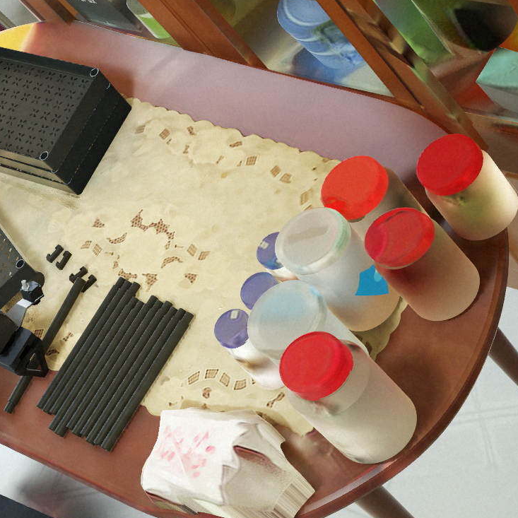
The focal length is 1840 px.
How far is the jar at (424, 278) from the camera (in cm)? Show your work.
Physical span ~ 10.5 cm
Opposite edges: (402, 298), (460, 248)
Span in the image = sqrt((460 - 402)**2 + (298 - 248)**2) = 77 px
Distance from the camera = focal length * physical span / span in the image = 1840 * 10.5 / 77 = 250.9 cm
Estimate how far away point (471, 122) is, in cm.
283.2
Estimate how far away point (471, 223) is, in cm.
260.1
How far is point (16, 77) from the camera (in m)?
3.266
